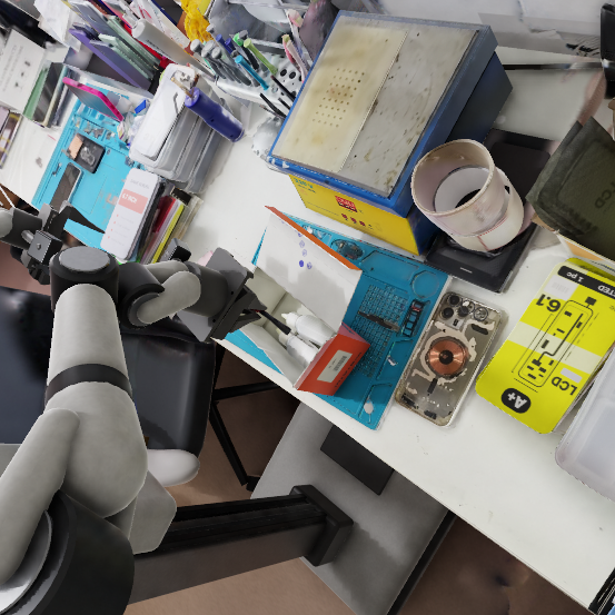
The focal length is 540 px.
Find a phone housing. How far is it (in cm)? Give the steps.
Pixel: (457, 319)
Edge pixels: (419, 415), (476, 300)
Apparent size = √((476 − 419)² + (415 − 300)²) = 128 px
Actual size ≈ 16.1 cm
Distance = focal length × actual size ÷ apparent size = 540 × 16.1 ÷ 128 = 67.9 cm
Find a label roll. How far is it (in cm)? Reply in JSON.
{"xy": [478, 239], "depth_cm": 62.1}
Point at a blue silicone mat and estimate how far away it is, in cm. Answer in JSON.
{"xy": [385, 295], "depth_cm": 74.8}
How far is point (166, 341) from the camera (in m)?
1.54
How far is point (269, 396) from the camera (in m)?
1.81
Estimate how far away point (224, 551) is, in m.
1.01
